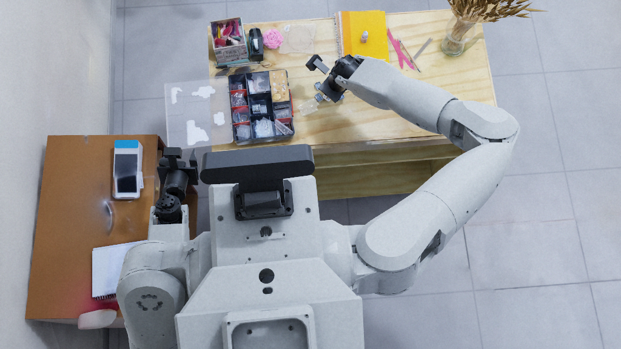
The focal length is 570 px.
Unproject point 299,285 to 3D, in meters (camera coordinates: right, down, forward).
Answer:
(-0.016, 0.165, 0.857)

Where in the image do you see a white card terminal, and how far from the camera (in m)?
[125, 161], 1.840 m

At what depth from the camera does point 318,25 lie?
1870mm

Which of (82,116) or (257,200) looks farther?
(82,116)

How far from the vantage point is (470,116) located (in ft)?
4.185

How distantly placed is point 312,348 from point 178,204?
2.499ft

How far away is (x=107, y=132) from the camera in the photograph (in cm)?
266.9

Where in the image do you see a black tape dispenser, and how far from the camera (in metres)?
(257, 54), 1.801 metres

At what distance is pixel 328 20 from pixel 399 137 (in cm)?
46.0

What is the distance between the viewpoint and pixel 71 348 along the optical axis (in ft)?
6.848

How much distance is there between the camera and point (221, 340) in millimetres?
831

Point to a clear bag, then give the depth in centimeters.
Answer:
(304, 43), 184.5 centimeters

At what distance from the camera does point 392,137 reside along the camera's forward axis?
176.1 centimetres

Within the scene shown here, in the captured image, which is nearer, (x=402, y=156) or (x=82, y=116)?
(x=402, y=156)

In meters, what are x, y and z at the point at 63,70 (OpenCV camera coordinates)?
(-0.943, -0.398, 2.199)

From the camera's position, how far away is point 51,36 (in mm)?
2106

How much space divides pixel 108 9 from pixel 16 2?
3.328 feet

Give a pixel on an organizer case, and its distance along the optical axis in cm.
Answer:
(199, 103), 174.2 cm

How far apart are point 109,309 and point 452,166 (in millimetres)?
1141

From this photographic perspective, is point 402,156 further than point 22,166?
Yes

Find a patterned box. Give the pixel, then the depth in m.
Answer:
(230, 54), 1.782 m

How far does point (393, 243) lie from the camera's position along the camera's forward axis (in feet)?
3.351
